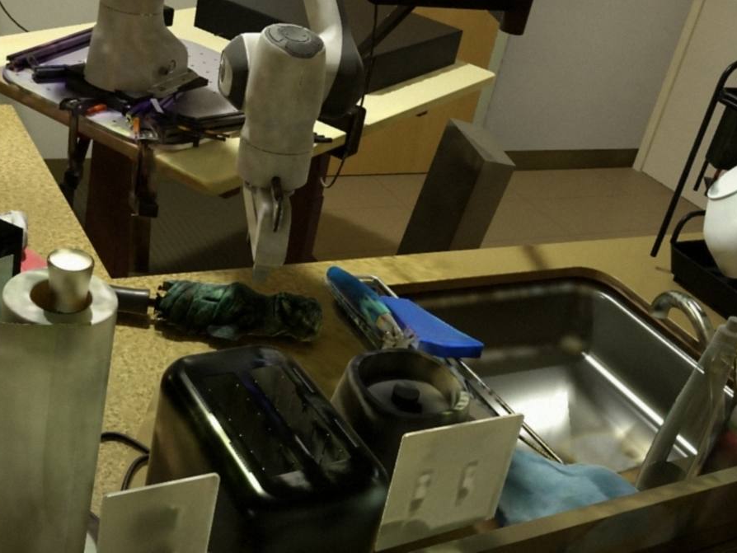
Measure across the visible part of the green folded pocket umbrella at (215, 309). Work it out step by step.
Actual size ≈ 7.2 cm
Edge pixels: (214, 337), (216, 283)
Size in pixels = sqrt((216 - 214)^2 + (337 - 283)^2) = 54 px
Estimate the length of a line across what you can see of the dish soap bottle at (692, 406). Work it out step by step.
Actual size ≈ 4.7 cm
Edge pixels: (676, 398), (715, 417)
Size in pixels = sqrt((715 - 676)^2 + (417 - 398)^2) = 43 px
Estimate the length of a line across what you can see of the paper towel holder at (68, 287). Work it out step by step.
Actual size ≈ 3.0 cm
Edge pixels: (48, 280), (90, 280)
Size in pixels = 90 - 48 = 42 px
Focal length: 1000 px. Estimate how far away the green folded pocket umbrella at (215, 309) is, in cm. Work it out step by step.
Distance = focal length * actual size / size in pixels = 1000 * 7.2 / 54 = 133.3 cm
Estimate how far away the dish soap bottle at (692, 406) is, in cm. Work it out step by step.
Distance = focal length * actual size / size in pixels = 1000 * 4.7 / 43 = 109.3 cm
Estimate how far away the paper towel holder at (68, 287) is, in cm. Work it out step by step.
Distance = focal length * actual size / size in pixels = 1000 * 3.0 / 42 = 71.4 cm
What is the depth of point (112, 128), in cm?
168.1
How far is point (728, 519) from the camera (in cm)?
114.2
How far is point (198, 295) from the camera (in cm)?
125.2
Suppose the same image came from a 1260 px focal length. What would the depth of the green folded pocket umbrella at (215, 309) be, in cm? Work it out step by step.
Distance = focal length * actual size / size in pixels = 1260 * 7.2 / 54 = 168.0 cm
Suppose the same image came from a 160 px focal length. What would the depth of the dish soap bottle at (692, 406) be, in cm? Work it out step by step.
Distance = focal length * actual size / size in pixels = 160 * 4.7 / 43 = 17.5 cm
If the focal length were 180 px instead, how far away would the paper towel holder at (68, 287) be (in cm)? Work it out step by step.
Distance = focal length * actual size / size in pixels = 180 * 3.0 / 42 = 12.9 cm
